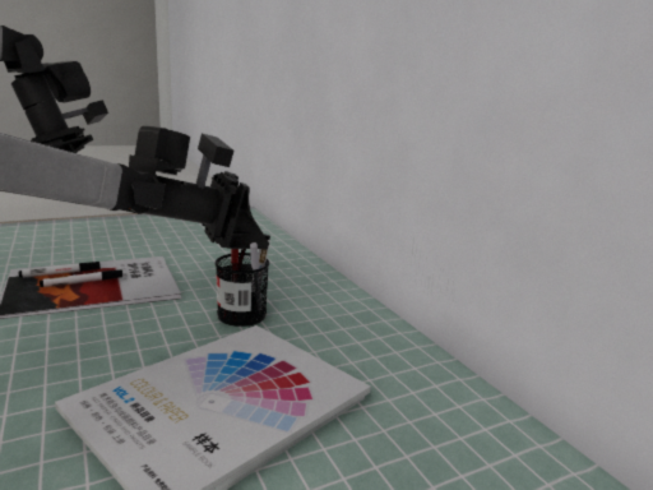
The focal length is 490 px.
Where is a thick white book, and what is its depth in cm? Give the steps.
Position in the image: (149, 423)
Edge pixels: (98, 459), (336, 368)
Size in the image = sqrt((336 - 98)^2 + (459 - 368)^2) = 255 px
Actual size: about 29.4 cm
Depth = focal length * actual size / size in the image = 490 * 29.4 / 255 = 56.5 cm
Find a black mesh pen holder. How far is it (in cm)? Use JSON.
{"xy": [227, 296], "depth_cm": 77.3}
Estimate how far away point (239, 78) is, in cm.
154.5
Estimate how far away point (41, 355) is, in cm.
67.3
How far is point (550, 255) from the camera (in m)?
0.571
